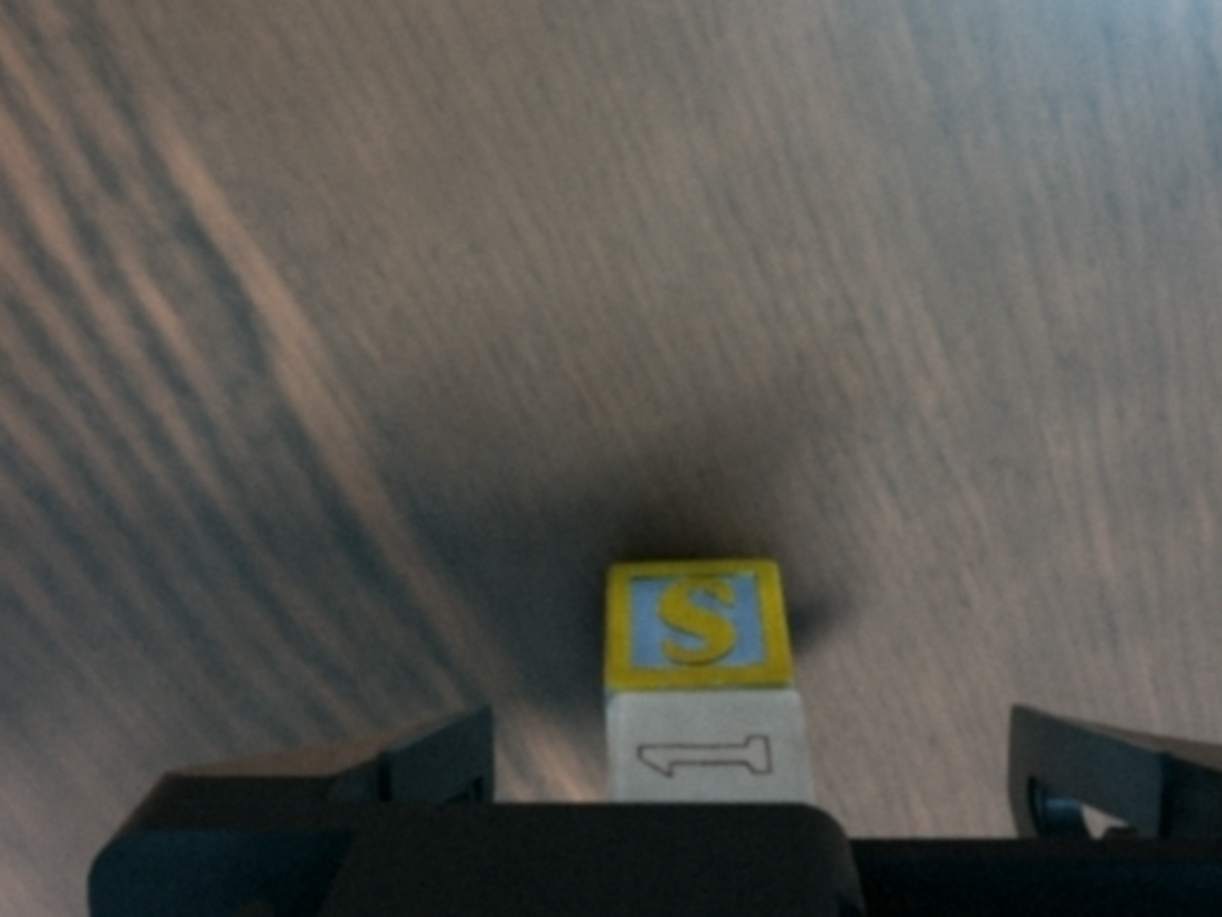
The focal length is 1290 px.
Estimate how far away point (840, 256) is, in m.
0.203
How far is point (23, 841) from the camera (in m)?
0.261
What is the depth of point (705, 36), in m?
0.184
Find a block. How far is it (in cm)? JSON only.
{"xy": [655, 653], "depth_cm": 21.3}
